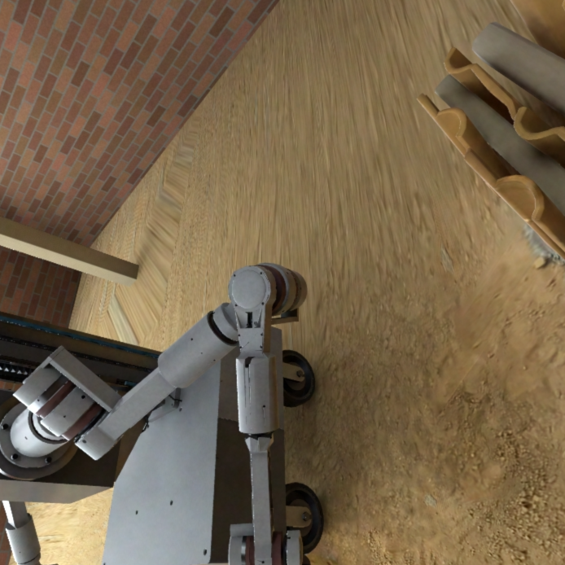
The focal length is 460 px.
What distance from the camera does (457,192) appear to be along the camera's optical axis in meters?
1.206

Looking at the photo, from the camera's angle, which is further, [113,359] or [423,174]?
[423,174]

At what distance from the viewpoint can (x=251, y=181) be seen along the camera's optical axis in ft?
7.361

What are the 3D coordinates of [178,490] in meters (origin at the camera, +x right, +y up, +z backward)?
(-0.237, -0.480, -1.090)

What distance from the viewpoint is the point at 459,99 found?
0.998 metres

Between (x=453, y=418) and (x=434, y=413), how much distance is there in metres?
0.049

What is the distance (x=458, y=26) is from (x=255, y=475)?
1430 mm

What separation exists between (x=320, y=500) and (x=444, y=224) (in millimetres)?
807

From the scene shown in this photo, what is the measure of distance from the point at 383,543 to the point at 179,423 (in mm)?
564

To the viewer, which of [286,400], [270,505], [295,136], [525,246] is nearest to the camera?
[270,505]

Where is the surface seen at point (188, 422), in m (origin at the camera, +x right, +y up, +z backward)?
(-0.228, -0.345, -1.158)

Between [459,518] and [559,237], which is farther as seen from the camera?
[459,518]

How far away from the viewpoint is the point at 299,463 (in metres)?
1.359

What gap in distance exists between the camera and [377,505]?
1101mm

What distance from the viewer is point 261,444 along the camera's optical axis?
600 millimetres

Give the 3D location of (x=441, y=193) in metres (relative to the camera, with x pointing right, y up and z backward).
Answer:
(0.437, 0.244, -1.249)

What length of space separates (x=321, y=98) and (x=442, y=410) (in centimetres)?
143.2

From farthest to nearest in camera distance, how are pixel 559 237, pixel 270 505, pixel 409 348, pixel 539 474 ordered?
pixel 409 348 → pixel 539 474 → pixel 559 237 → pixel 270 505

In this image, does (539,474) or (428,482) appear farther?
(428,482)

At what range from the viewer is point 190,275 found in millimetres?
2466

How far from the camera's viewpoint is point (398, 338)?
47.68 inches

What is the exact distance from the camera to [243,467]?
104.4 cm

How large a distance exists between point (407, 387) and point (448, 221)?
0.445 m
